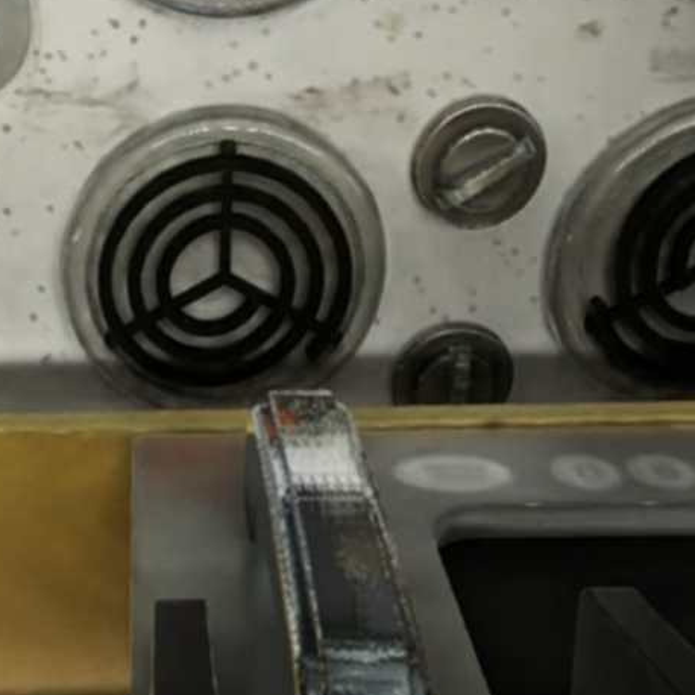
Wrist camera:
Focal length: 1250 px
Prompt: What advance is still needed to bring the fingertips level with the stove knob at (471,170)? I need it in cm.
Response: 34.9 cm

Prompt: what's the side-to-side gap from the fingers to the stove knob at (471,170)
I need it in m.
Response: Right: 0.091 m

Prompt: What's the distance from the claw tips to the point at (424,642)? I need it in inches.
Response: 2.0 in

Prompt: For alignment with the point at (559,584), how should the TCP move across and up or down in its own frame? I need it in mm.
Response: Right: 48 mm, down: 25 mm

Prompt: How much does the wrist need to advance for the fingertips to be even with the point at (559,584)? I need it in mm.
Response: 74 mm

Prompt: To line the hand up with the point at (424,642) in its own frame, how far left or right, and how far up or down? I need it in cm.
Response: Right: 1.5 cm, down: 2.2 cm

